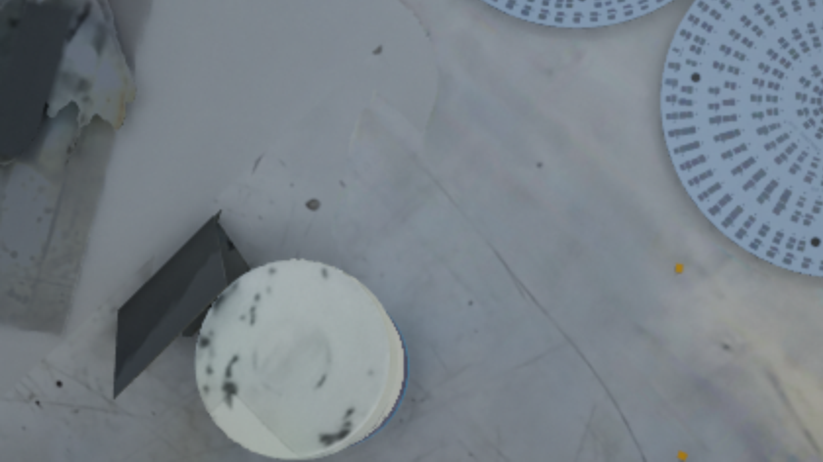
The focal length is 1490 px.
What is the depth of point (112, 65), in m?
0.56
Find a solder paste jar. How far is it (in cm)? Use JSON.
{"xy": [273, 372], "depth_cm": 46.0}
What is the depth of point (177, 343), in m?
0.54
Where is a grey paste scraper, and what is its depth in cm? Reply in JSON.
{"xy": [194, 271], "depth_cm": 50.2}
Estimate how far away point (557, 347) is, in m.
0.53
